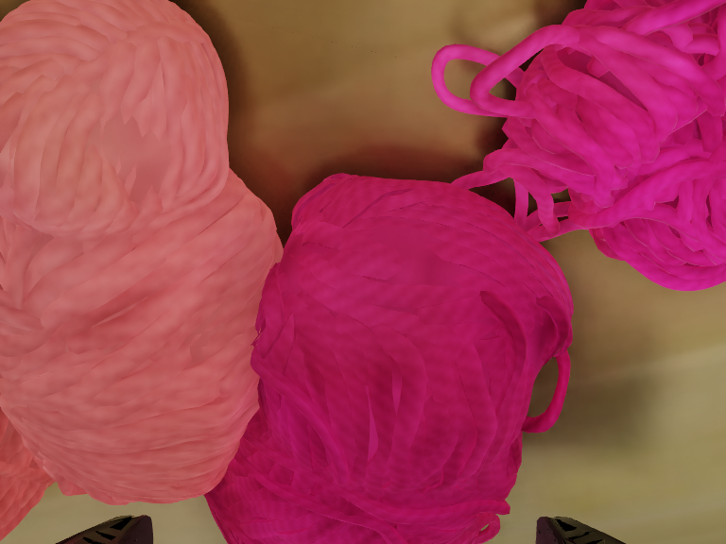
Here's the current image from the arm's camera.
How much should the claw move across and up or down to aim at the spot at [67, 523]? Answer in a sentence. In the plane perpendicular to the gripper's axis, the tool must move to align with the spot at [67, 523] by 71mm left and 27mm down.
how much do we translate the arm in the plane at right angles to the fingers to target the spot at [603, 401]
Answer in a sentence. To point right at the spot at [603, 401], I need to shift 56mm right and 15mm up.
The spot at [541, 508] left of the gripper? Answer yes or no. No.
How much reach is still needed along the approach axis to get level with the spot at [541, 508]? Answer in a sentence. The forward offset of the spot at [541, 508] from the gripper's fingertips along the gripper's axis is 26mm.
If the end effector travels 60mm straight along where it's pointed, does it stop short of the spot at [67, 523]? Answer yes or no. No.
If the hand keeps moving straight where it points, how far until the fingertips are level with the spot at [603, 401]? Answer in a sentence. For the fingertips to be even with the spot at [603, 401], the arm must advance 14mm.
